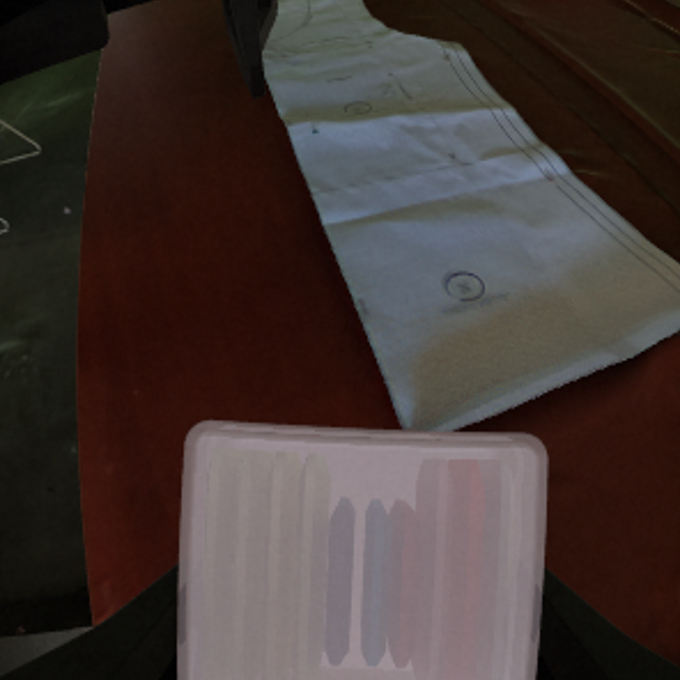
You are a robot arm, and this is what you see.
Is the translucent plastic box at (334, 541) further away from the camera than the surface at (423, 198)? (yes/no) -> no
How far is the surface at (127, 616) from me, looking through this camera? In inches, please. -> 3.0
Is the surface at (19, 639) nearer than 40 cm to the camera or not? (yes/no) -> no
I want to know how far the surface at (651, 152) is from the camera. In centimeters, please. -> 45.9
